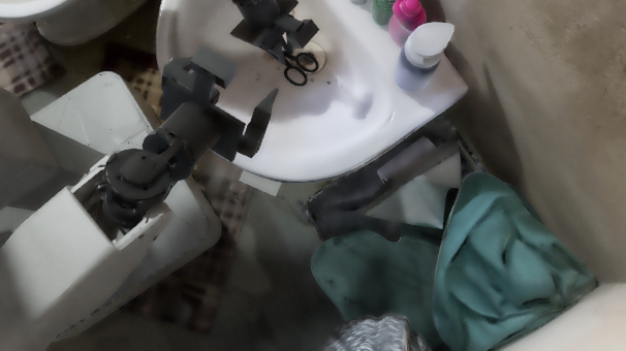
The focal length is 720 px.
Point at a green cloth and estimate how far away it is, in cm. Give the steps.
Position in the image: (482, 253)
Edges: (434, 324), (540, 222)
Apparent size = √((540 − 434)² + (324 − 222)²) = 147 px
Real size ≈ 23.1 cm
Depth = focal length × real size ÷ apparent size = 720 × 23.1 ÷ 147 = 113.1 cm
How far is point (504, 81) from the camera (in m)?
0.968
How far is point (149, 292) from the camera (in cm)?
191.4
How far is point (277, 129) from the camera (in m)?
1.232
